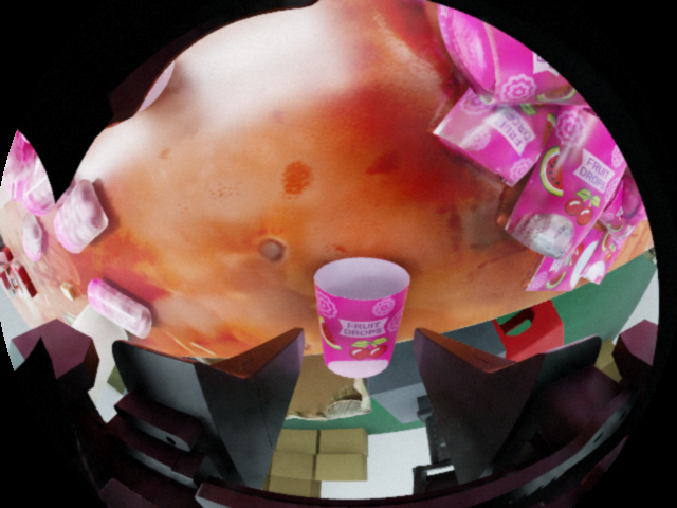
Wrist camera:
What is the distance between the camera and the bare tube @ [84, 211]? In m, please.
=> 0.078m.
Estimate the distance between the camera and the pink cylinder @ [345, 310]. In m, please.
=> 0.094m.
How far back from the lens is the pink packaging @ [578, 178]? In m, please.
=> 0.055m.
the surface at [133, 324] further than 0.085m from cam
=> Yes.
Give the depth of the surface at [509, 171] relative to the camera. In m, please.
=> 0.073m.
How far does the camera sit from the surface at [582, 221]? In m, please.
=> 0.064m.
